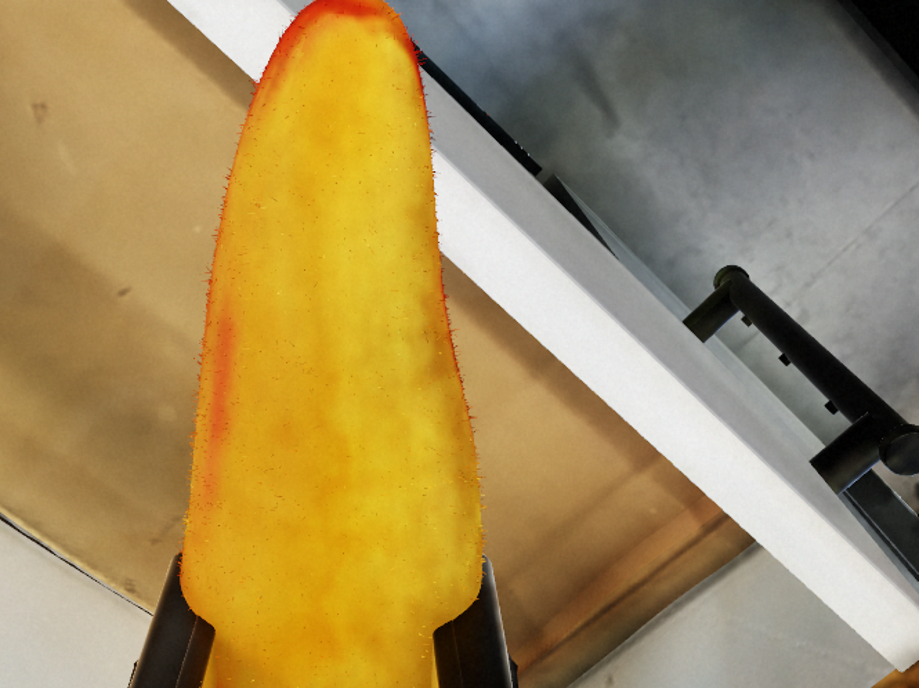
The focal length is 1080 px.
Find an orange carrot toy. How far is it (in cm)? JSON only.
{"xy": [322, 444], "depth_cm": 10.3}
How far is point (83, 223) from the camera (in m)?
0.253
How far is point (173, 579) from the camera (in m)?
0.118
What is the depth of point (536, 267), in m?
0.180
